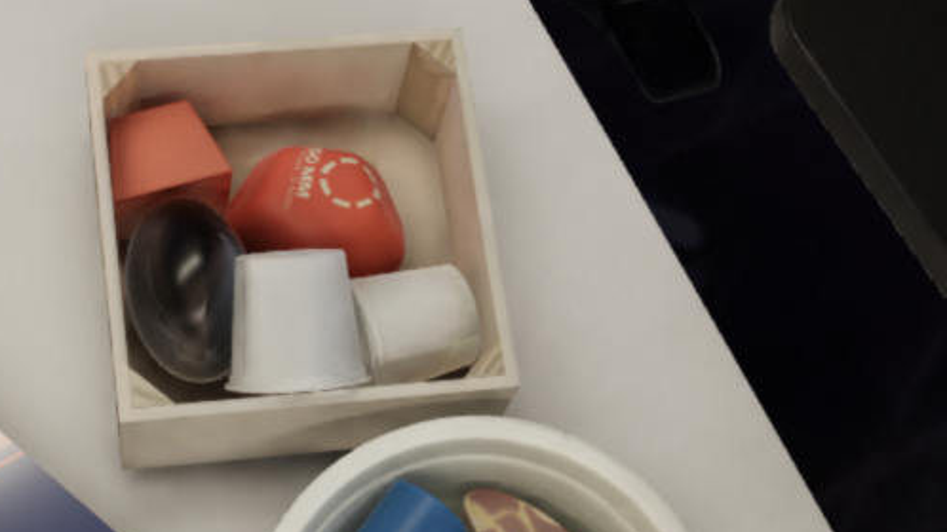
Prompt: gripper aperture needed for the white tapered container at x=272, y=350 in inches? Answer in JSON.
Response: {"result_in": 1.6}

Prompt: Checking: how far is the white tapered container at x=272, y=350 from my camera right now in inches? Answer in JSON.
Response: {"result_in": 24.7}

